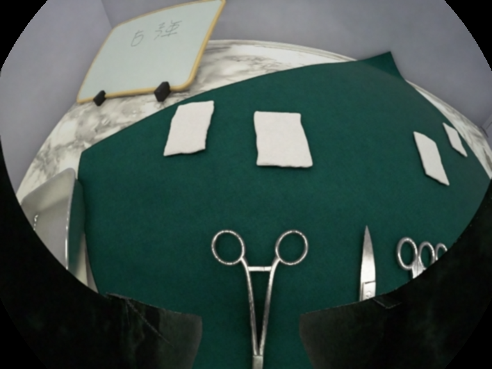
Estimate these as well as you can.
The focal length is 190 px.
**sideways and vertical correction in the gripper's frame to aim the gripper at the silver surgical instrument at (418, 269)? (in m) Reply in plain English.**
In the gripper's own frame, pointing the fingers straight at the silver surgical instrument at (418, 269) calls for a shift of 0.145 meters right and 0.014 meters down.

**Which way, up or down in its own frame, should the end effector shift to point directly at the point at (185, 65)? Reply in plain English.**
In gripper coordinates, pointing straight at the point at (185, 65) requires the gripper to move up.

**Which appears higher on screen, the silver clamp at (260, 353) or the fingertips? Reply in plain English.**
In the picture, the fingertips appear higher than the silver clamp at (260, 353).

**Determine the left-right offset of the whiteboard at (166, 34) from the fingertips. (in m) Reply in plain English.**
The horizontal offset in the image from the tool tip to the whiteboard at (166, 34) is 0.144 meters left.

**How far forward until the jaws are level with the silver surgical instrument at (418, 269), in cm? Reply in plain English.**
The remaining forward travel before the fingers are even with the silver surgical instrument at (418, 269) is 2.8 centimeters.

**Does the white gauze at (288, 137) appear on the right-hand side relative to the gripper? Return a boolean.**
True

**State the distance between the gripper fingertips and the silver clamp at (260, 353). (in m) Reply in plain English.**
The silver clamp at (260, 353) is located 0.051 meters from the end effector's fingertips.

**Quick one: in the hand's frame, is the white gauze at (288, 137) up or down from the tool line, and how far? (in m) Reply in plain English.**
The up/down move of the end effector in its own frame that lines it up with the white gauze at (288, 137) is 0.100 meters up.

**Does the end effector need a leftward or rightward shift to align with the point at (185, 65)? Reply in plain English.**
Aligning the TCP with the point at (185, 65) requires a shift to the left.

